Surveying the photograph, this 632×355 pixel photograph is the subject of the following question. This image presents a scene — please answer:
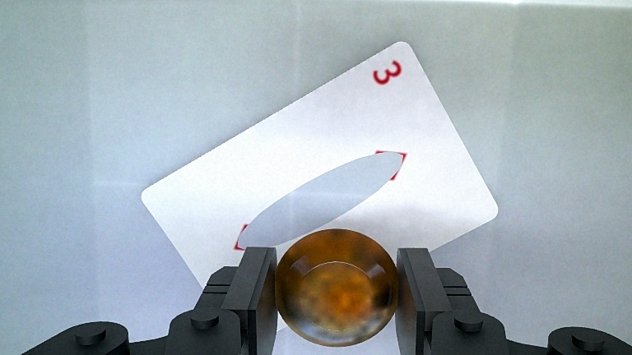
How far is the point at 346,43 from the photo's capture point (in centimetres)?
17.7

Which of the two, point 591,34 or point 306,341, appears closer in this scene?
point 591,34

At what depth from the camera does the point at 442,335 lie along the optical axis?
0.356 feet

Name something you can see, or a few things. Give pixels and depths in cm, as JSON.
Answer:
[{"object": "glossy amber-brown disc", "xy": [313, 286], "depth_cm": 15.0}, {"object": "playing card", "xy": [392, 96], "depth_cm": 18.0}]

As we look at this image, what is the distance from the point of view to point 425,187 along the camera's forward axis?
186 millimetres

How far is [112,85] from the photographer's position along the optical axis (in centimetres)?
18.3

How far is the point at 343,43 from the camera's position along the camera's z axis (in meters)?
0.18

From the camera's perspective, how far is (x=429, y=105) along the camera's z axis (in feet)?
0.59

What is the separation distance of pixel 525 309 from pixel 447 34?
3.32 inches

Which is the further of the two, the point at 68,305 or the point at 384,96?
the point at 68,305

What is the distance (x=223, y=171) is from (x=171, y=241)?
27 mm

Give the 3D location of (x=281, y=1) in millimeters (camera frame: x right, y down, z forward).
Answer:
(-9, -47, 175)

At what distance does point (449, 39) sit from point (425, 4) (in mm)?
11

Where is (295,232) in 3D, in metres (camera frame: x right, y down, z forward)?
(-0.006, 0.016, 0.191)

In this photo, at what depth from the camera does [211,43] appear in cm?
17.9

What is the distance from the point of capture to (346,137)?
0.601 feet

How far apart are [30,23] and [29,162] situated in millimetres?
39
